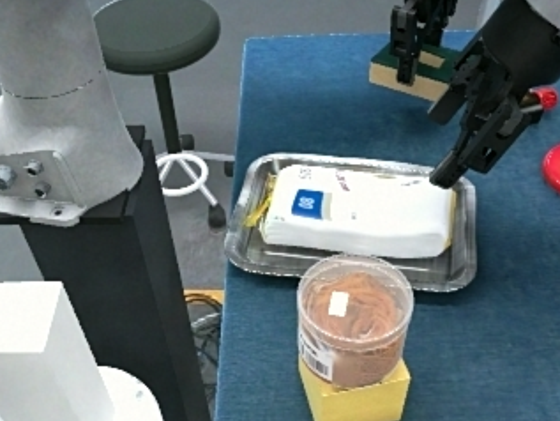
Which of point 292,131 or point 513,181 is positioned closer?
point 513,181

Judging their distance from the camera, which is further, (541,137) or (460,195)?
(541,137)

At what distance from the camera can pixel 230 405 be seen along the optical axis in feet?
1.797

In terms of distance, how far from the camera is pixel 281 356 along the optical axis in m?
0.584

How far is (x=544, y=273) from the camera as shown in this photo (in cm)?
65.1

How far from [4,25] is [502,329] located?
1.748 feet

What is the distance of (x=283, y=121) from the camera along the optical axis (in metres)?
0.847

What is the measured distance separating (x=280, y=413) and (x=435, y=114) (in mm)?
327

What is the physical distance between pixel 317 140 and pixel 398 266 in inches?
8.83

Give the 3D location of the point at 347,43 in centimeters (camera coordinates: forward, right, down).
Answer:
(98.0, 9.6, -24.1)

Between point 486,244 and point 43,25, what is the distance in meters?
0.483

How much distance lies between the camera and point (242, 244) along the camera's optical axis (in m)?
0.677

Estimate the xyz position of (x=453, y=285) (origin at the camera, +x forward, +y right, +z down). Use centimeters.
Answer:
(61.7, 16.3, 7.2)

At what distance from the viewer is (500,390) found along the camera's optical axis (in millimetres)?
556

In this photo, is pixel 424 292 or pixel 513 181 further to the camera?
pixel 513 181

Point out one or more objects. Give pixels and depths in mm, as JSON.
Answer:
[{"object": "clear plastic tub", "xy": [352, 370], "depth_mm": 464}, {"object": "yellow cube", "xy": [357, 407], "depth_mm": 504}]

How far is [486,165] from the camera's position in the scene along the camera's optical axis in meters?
0.544

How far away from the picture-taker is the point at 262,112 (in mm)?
862
